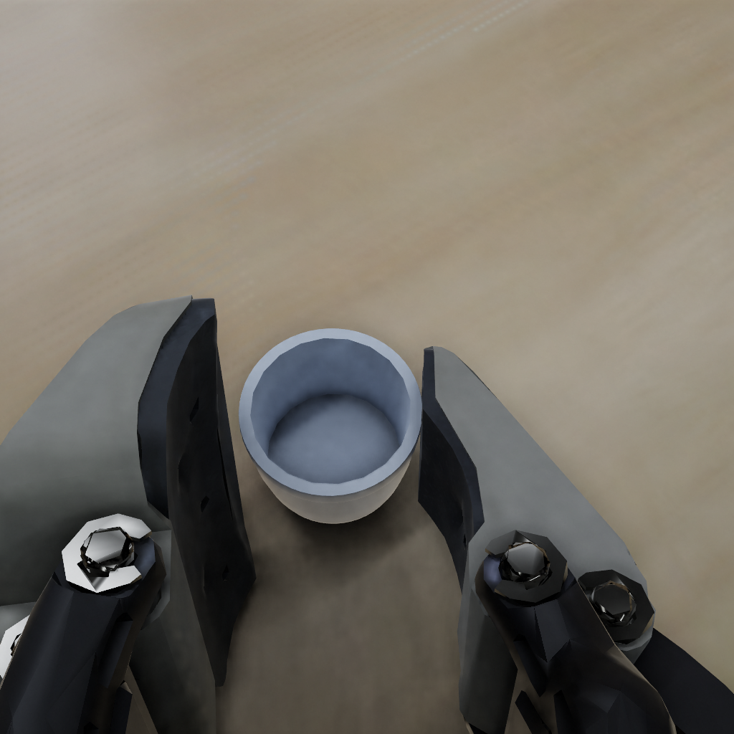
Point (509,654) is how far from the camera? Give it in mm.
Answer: Estimated at 90 mm.
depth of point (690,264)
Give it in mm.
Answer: That's 172 mm.
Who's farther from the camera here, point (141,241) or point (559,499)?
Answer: Point (141,241) is the more distant one.
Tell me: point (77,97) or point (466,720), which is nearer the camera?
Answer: Point (466,720) is nearer the lens.
